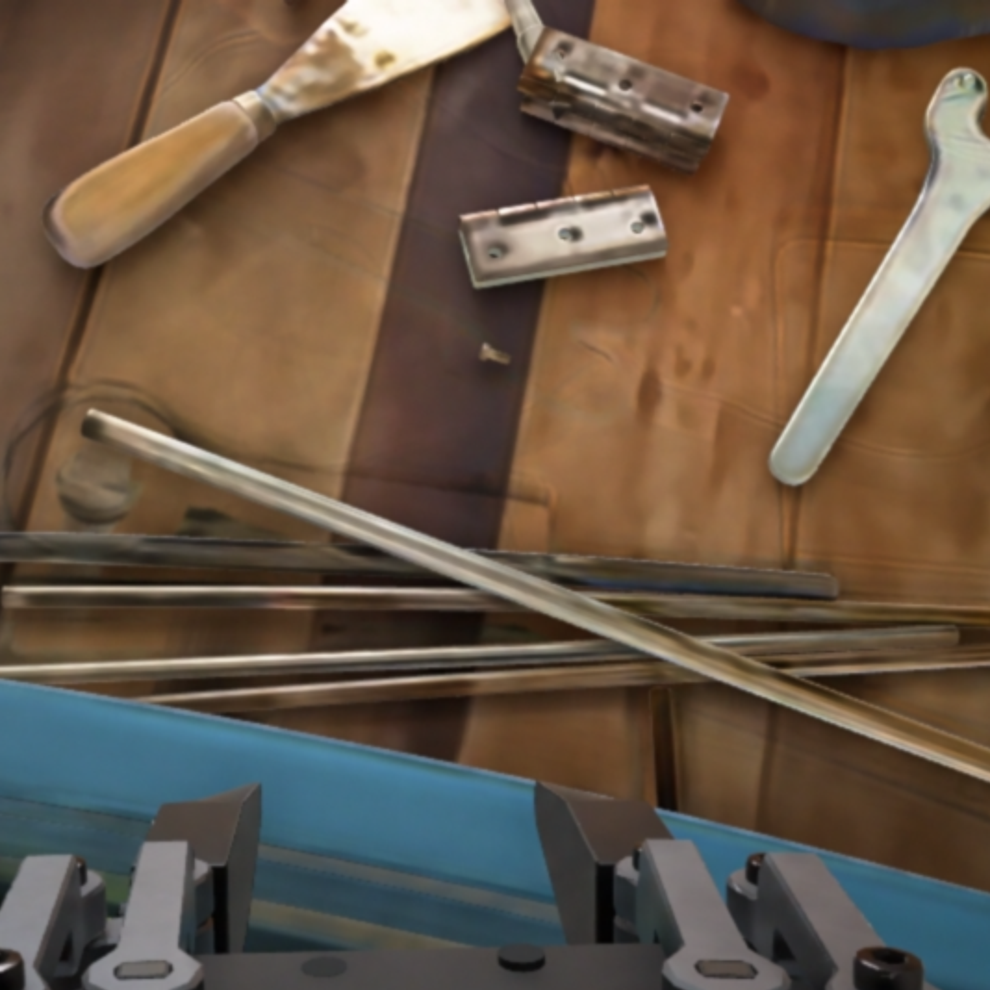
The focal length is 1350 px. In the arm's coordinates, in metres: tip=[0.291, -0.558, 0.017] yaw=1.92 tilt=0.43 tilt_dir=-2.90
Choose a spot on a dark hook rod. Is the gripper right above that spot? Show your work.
Dark hook rod: pixel (108, 545)
Where the gripper would land: (387, 816)
Gap right in the image ≈ -0.071 m
Gap up in the image ≈ 0.091 m
Image right, in the arm's axes = (cos(yaw), sin(yaw)) = (cos(1.92), sin(1.92)) = (-0.342, 0.940)
Image up, in the arm's axes = (-sin(yaw), cos(yaw)) = (-0.940, -0.342)
Move = gap right × image right + gap up × image up = -0.071 × (-0.342, 0.940) + 0.091 × (-0.940, -0.342) = (-0.061, -0.098) m
Target = tip + move = (0.291, -0.558) + (-0.061, -0.098) = (0.230, -0.656) m
Distance to move = √((-0.061)² + (-0.098)²) = 0.115 m
Lined up (within 0.02 m)? 0.115 ≥ 0.02, so no
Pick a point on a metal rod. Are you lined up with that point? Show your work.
Metal rod: pixel (447, 688)
Where the gripper would land: (387, 816)
Gap right in the image ≈ 0.026 m
Gap up in the image ≈ 0.049 m
Image right, in the arm's axes = (cos(yaw), sin(yaw)) = (cos(1.92), sin(1.92)) = (-0.342, 0.940)
Image up, in the arm's axes = (-sin(yaw), cos(yaw)) = (-0.940, -0.342)
Move = gap right × image right + gap up × image up = 0.026 × (-0.342, 0.940) + 0.049 × (-0.940, -0.342) = (-0.055, 0.008) m
Target = tip + move = (0.291, -0.558) + (-0.055, 0.008) = (0.236, -0.550) m
Distance to move = √((-0.055)² + 0.008²) = 0.056 m
Lined up (within 0.02 m)? 0.056 ≥ 0.02, so no
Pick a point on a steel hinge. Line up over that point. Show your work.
Steel hinge: pixel (544, 254)
Where the gripper would land: (387, 816)
Gap right in the image ≈ 0.061 m
Gap up in the image ≈ 0.188 m
Image right, in the arm's axes = (cos(yaw), sin(yaw)) = (cos(1.92), sin(1.92)) = (-0.342, 0.940)
Image up, in the arm's axes = (-sin(yaw), cos(yaw)) = (-0.940, -0.342)
Move = gap right × image right + gap up × image up = 0.061 × (-0.342, 0.940) + 0.188 × (-0.940, -0.342) = (-0.198, -0.007) m
Target = tip + move = (0.291, -0.558) + (-0.198, -0.007) = (0.093, -0.565) m
Distance to move = √((-0.198)² + (-0.007)²) = 0.198 m
Already lined up (within 0.02 m)? 0.198 ≥ 0.02, so no
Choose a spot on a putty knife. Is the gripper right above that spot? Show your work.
Putty knife: pixel (152, 182)
Where the gripper would land: (387, 816)
Gap right in the image ≈ -0.062 m
Gap up in the image ≈ 0.207 m
Image right, in the arm's axes = (cos(yaw), sin(yaw)) = (cos(1.92), sin(1.92)) = (-0.342, 0.940)
Image up, in the arm's axes = (-sin(yaw), cos(yaw)) = (-0.940, -0.342)
Move = gap right × image right + gap up × image up = -0.062 × (-0.342, 0.940) + 0.207 × (-0.940, -0.342) = (-0.173, -0.129) m
Target = tip + move = (0.291, -0.558) + (-0.173, -0.129) = (0.118, -0.687) m
Distance to move = √((-0.173)² + (-0.129)²) = 0.216 m
Lined up (within 0.02 m)? 0.216 ≥ 0.02, so no
